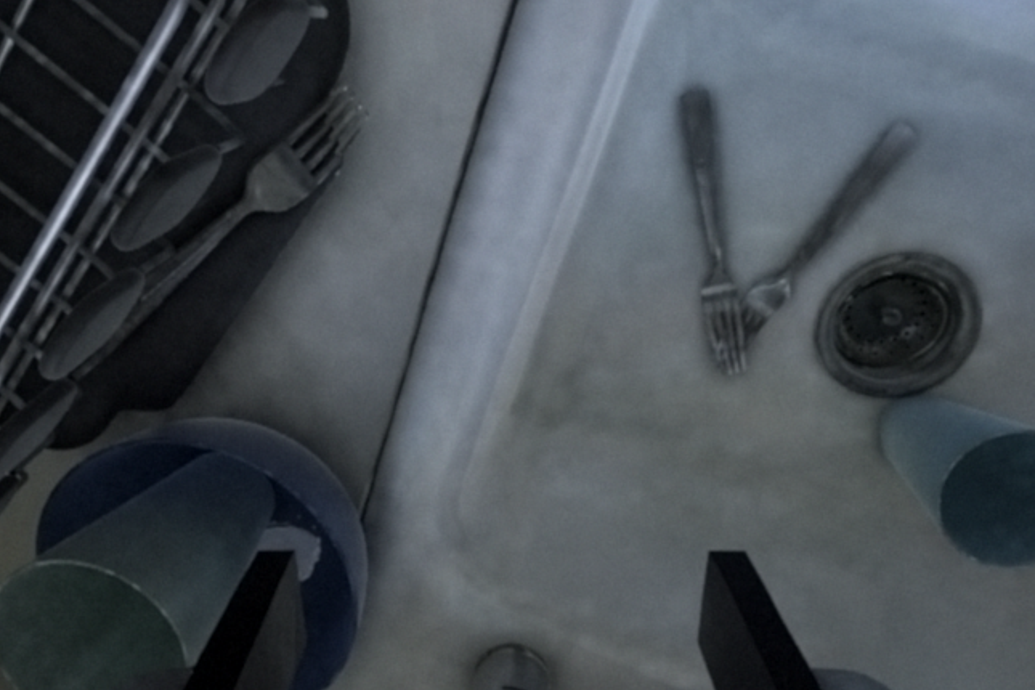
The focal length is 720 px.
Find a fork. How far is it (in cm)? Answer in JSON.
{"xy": [719, 284], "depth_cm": 53.1}
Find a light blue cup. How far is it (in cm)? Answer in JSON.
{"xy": [1010, 491], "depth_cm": 48.7}
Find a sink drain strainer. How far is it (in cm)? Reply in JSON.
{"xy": [891, 329], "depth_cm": 55.7}
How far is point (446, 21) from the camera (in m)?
0.327
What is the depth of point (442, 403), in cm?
36.7
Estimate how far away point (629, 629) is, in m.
0.421
